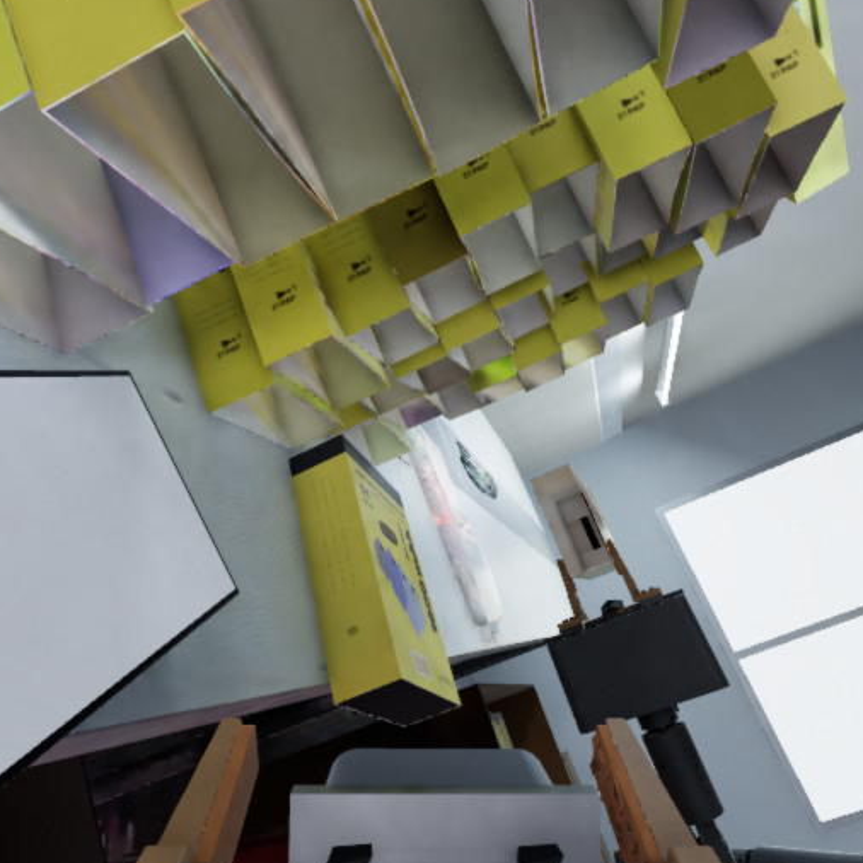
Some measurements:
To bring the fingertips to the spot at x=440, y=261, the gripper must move 16 millimetres right, 95 millimetres up and 300 millimetres forward.
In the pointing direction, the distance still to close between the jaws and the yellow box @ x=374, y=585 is 252 millimetres.
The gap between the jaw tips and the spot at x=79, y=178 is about 265 millimetres.
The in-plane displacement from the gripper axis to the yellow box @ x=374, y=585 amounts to 25 millimetres left and 97 millimetres down.
